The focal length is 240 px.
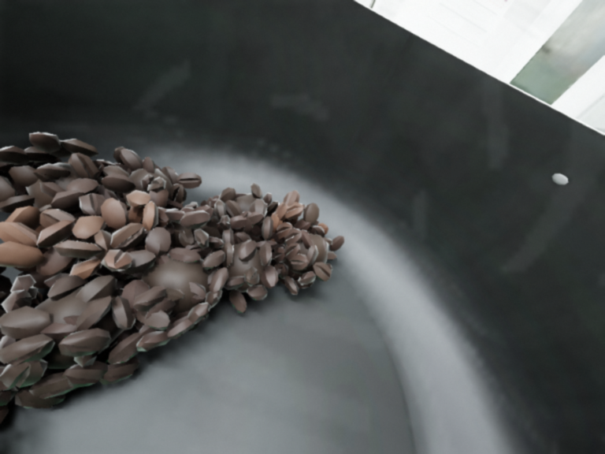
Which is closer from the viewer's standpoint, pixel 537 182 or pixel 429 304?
pixel 537 182

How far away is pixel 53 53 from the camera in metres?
0.086

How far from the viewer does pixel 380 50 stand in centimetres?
10.6

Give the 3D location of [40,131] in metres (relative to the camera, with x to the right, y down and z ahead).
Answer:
(-0.105, -0.038, 0.096)

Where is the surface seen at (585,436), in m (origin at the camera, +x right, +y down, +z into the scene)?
(0.089, 0.066, 0.076)

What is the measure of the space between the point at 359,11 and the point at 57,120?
0.133 m

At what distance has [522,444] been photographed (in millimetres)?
86

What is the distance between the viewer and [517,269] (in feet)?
0.327

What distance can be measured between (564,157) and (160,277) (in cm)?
14.7

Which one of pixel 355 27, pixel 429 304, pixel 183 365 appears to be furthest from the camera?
pixel 429 304

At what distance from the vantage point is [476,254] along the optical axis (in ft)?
0.368

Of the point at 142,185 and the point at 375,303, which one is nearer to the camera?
the point at 142,185

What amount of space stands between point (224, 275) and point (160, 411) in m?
0.043

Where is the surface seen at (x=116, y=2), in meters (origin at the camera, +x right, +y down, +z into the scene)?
(-0.067, -0.080, 0.086)

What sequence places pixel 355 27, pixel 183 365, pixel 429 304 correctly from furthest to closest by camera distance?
1. pixel 429 304
2. pixel 355 27
3. pixel 183 365

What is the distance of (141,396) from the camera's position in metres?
0.073

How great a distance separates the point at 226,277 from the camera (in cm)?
8.4

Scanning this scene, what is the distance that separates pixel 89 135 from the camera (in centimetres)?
10.8

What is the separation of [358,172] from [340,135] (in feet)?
0.075

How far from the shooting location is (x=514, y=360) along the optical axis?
0.097 metres

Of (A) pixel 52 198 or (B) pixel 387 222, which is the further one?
(B) pixel 387 222

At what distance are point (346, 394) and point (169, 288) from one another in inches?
3.05

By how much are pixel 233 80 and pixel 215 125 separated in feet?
0.084
